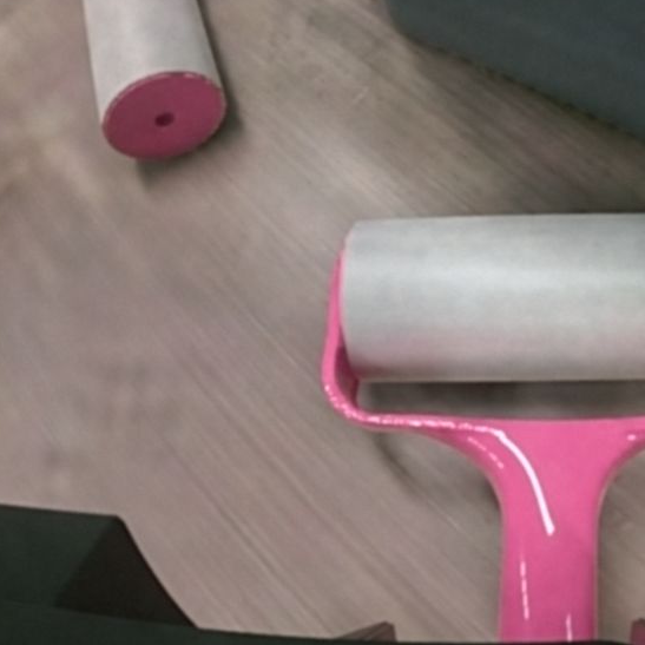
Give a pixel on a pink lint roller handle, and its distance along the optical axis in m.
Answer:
(561,459), 0.148 m

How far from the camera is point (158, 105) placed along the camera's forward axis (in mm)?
230

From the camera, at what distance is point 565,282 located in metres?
0.161

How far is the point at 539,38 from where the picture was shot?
19.5 centimetres

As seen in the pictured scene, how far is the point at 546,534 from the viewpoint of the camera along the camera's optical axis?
14.2 centimetres

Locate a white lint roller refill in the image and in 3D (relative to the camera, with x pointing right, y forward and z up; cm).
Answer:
(142, 34), at (-6.2, 22.6, 9.3)

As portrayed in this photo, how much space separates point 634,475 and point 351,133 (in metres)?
0.141

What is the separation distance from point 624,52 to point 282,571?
0.566ft

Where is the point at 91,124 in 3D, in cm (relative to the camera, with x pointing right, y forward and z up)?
(-9.4, 27.6, 7.7)

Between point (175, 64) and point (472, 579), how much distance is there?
0.583 ft

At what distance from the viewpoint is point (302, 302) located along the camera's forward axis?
22.5cm

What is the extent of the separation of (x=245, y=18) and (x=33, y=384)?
0.158 meters

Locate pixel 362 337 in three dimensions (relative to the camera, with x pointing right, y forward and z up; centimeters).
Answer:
(1.0, 17.7, -0.4)

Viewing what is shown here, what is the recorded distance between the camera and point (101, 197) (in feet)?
0.860

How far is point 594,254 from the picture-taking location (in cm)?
16.0

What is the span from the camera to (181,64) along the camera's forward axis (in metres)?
0.222
